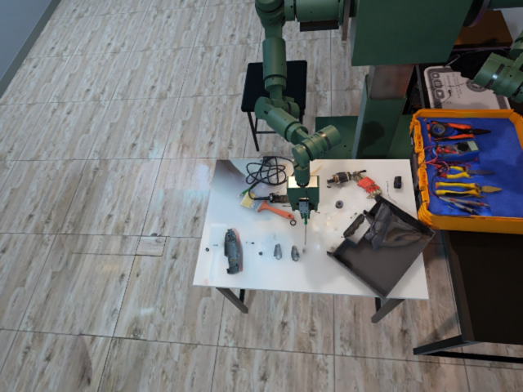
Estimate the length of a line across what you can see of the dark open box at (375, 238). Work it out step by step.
Real size ~ 22.3 cm
Edges: (353, 221), (410, 266)
Size in pixels = sqrt((410 - 353)**2 + (266 - 221)**2) = 73 px
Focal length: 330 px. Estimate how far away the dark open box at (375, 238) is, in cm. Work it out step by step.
Distance from the camera = focal length * real size / size in pixels = 330 * 22.3 / 73 = 100.8 cm
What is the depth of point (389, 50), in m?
1.04
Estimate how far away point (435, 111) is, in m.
1.24
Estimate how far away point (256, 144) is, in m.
2.22
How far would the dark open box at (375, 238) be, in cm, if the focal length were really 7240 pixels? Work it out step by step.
Distance from the camera = focal length * real size / size in pixels = 7240 * 22.3 / 73 = 2211.7 cm
